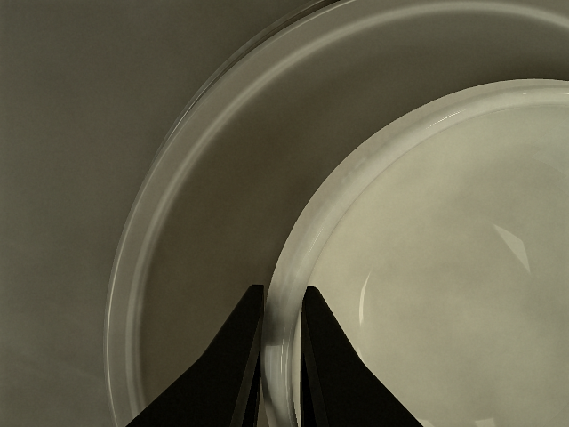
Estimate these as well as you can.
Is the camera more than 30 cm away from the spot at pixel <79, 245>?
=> No
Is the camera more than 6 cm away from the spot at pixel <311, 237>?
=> Yes
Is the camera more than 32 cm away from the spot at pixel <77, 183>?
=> No
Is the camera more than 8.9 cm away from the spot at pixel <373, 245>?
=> Yes
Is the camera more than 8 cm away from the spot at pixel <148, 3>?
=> Yes
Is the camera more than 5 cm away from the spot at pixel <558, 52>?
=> Yes
